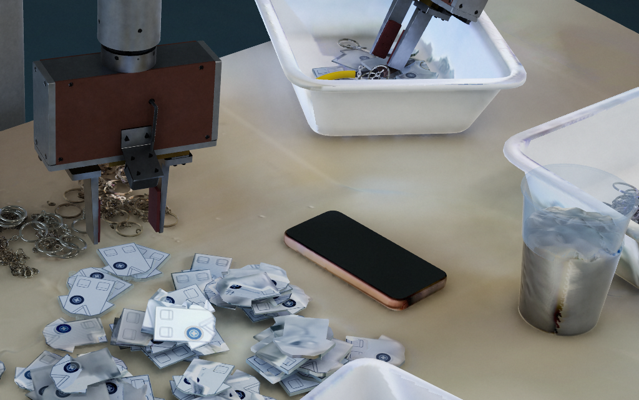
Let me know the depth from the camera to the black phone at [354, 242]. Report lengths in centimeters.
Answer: 138 cm
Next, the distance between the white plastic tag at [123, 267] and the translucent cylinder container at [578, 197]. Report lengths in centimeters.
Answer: 41 cm
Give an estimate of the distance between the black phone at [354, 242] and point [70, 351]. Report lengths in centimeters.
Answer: 30 cm
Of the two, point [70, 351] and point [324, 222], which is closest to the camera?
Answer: Point [70, 351]
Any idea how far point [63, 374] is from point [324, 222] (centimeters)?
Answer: 34 cm
